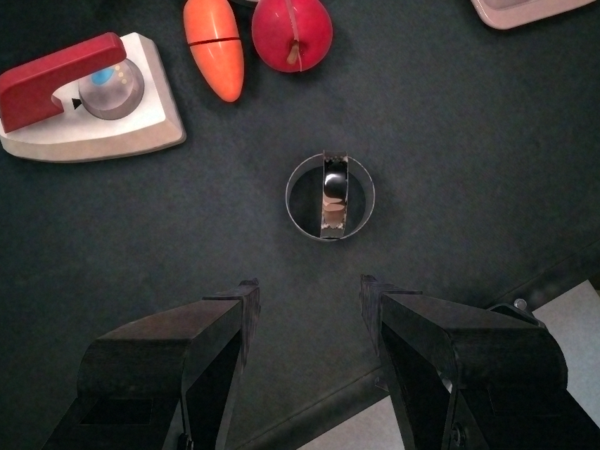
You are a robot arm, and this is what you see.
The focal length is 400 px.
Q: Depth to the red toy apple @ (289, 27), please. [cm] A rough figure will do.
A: About 24 centimeters.
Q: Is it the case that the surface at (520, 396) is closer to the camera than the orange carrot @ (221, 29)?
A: Yes.
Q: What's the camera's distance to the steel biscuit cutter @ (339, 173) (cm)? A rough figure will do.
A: About 21 centimeters.
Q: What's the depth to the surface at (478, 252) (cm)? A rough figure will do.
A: About 28 centimeters.
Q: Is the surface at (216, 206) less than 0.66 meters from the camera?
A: Yes.
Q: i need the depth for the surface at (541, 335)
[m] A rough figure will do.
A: About 0.08 meters.
